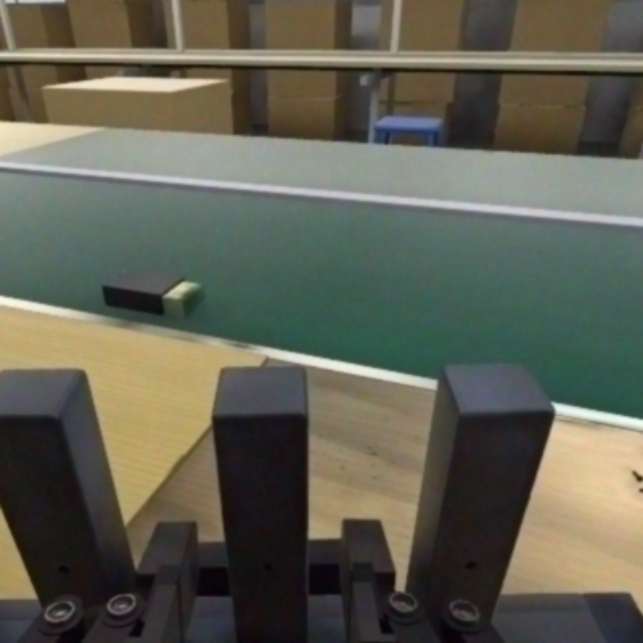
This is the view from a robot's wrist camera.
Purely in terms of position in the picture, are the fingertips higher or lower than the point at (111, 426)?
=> lower
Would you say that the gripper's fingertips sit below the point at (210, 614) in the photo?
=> no
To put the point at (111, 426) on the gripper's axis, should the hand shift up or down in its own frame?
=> down
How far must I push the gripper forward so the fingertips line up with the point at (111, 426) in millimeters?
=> 162 mm
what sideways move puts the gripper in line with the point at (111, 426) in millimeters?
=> left by 90 mm
